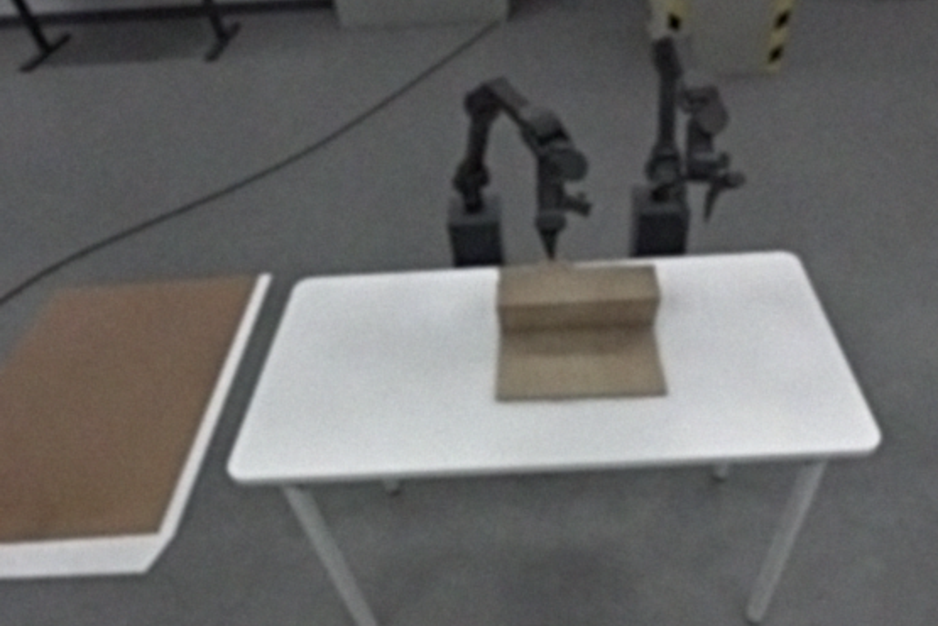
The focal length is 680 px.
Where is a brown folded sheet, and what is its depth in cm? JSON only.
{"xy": [610, 318], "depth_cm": 143.1}
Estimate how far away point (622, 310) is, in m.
1.405
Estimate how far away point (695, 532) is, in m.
2.029
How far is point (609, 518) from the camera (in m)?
2.076
